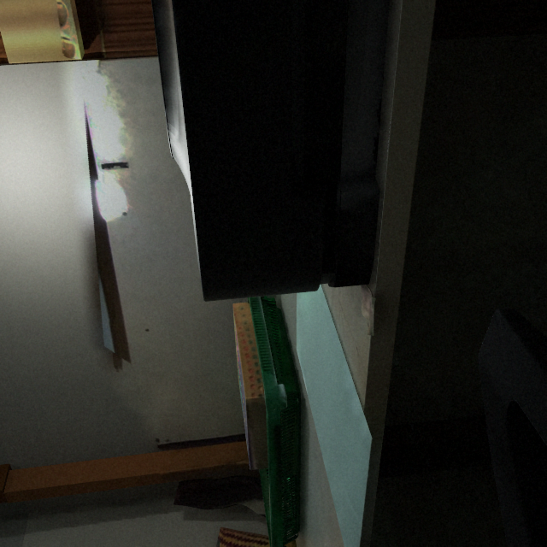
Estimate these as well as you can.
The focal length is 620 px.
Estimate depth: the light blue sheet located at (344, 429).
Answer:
55.1 cm
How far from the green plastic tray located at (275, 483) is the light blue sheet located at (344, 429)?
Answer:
37.2 cm
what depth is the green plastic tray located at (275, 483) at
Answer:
88.2 cm
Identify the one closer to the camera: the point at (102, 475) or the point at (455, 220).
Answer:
The point at (455, 220)
